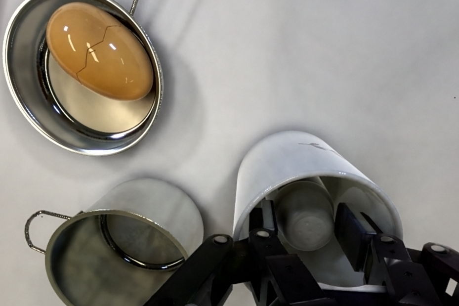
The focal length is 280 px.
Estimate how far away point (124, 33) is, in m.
0.16
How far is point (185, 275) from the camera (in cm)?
9.6
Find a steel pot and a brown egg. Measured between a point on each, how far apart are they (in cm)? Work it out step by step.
Steel pot: pixel (127, 224), depth ≈ 24.4 cm
Brown egg: pixel (120, 59), depth ≈ 15.9 cm
Difference across the image ≈ 10.7 cm
Depth difference = 24.4 - 15.9 = 8.5 cm
Distance = √(difference across the image² + depth difference²) = √(10.7² + 8.5²) = 13.7 cm
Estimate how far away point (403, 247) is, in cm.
11.6
